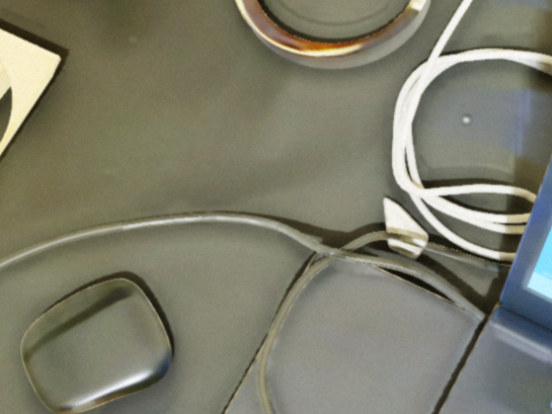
what's the real distance the wooden plate @ <30, 77> to the white cable coil @ <431, 66>
Use centimeters.

18.6 cm

Estimate the camera's range to the wooden plate @ <30, 77>. Use centimeters.

52.7 cm

Check whether the distance from the camera to the ring @ <349, 59> is below 30 cm. Yes or no?

No

what is distance of the black rounded case @ <103, 336> to the camera
Use centimeters.

47.7 cm

is pixel <526, 310> closer than 20 cm to the camera
Yes or no?

No

What's nearer the camera in this picture, pixel <511, 372> or the white cable coil @ <431, 66>?

Pixel <511, 372>

Distance between the black rounded case @ <103, 336> and the ring @ <349, 59> please
Use centimeters.

16.9 cm

